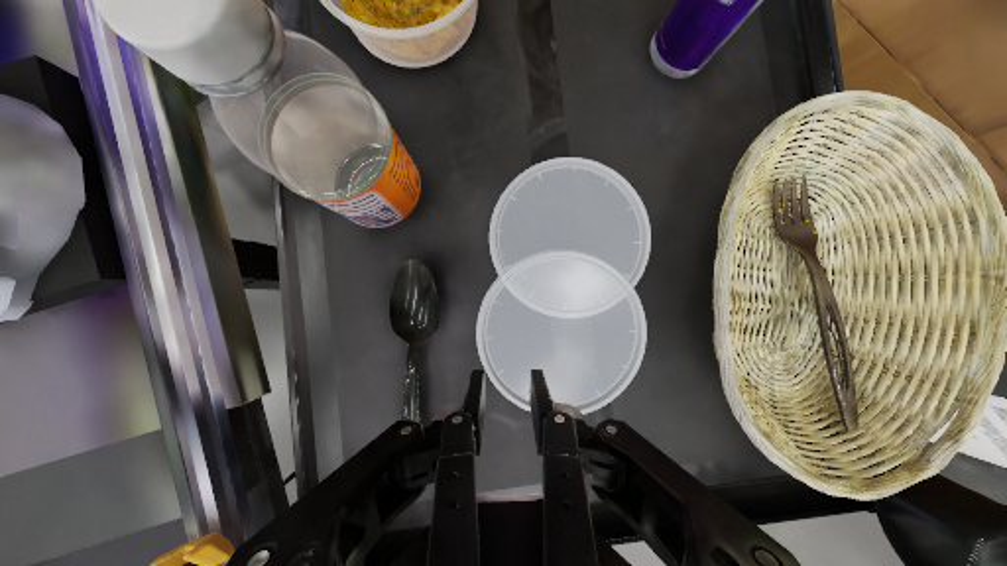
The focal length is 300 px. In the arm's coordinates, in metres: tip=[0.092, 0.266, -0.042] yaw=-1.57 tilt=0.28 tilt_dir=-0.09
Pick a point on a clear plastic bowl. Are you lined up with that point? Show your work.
Clear plastic bowl: pixel (429, 48)
Going straight down, the gripper lands at: (504, 363)
Gap right in the picture ≈ -0.054 m
Gap up in the picture ≈ 0.222 m
Picture right, in the arm's axes = (cos(yaw), sin(yaw)) = (cos(-1.57), sin(-1.57)) = (0.001, -1.000)
Picture up, in the arm's axes = (-sin(yaw), cos(yaw)) = (1.000, 0.001)
Move = gap right × picture right + gap up × picture up = -0.054 × (0.001, -1.000) + 0.222 × (1.000, 0.001) = (0.222, 0.054) m
Goal = tip + move = (0.092, 0.266) + (0.222, 0.054) = (0.314, 0.320) m
Length of the move = √(0.222² + 0.054²) = 0.228 m
Lined up (within 0.02 m)? 0.228 ≥ 0.02, so no
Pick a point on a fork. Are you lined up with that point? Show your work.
Fork: pixel (799, 232)
Going straight down, the gripper lands at: (504, 363)
Gap right in the picture ≈ 0.212 m
Gap up in the picture ≈ 0.095 m
Picture right, in the arm's axes = (cos(yaw), sin(yaw)) = (cos(-1.57), sin(-1.57)) = (0.001, -1.000)
Picture up, in the arm's axes = (-sin(yaw), cos(yaw)) = (1.000, 0.001)
Move = gap right × picture right + gap up × picture up = 0.212 × (0.001, -1.000) + 0.095 × (1.000, 0.001) = (0.095, -0.212) m
Goal = tip + move = (0.092, 0.266) + (0.095, -0.212) = (0.187, 0.054) m
Length of the move = √(0.095² + (-0.212)²) = 0.232 m
Lined up (within 0.02 m)? 0.232 ≥ 0.02, so no
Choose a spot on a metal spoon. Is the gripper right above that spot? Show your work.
Metal spoon: pixel (410, 299)
Going straight down, the gripper lands at: (504, 363)
Gap right in the picture ≈ -0.068 m
Gap up in the picture ≈ 0.045 m
Picture right, in the arm's axes = (cos(yaw), sin(yaw)) = (cos(-1.57), sin(-1.57)) = (0.001, -1.000)
Picture up, in the arm's axes = (-sin(yaw), cos(yaw)) = (1.000, 0.001)
Move = gap right × picture right + gap up × picture up = -0.068 × (0.001, -1.000) + 0.045 × (1.000, 0.001) = (0.045, 0.068) m
Goal = tip + move = (0.092, 0.266) + (0.045, 0.068) = (0.137, 0.334) m
Length of the move = √(0.045² + 0.068²) = 0.082 m
Lined up (within 0.02 m)? 0.082 ≥ 0.02, so no
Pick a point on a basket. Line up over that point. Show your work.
Basket: pixel (980, 315)
Going straight down, the gripper lands at: (504, 363)
Gap right in the picture ≈ 0.275 m
Gap up in the picture ≈ 0.038 m
Picture right, in the arm's axes = (cos(yaw), sin(yaw)) = (cos(-1.57), sin(-1.57)) = (0.001, -1.000)
Picture up, in the arm's axes = (-sin(yaw), cos(yaw)) = (1.000, 0.001)
Move = gap right × picture right + gap up × picture up = 0.275 × (0.001, -1.000) + 0.038 × (1.000, 0.001) = (0.038, -0.275) m
Goal = tip + move = (0.092, 0.266) + (0.038, -0.275) = (0.130, -0.009) m
Length of the move = √(0.038² + (-0.275)²) = 0.278 m
Lined up already (within 0.02 m)? 0.278 ≥ 0.02, so no
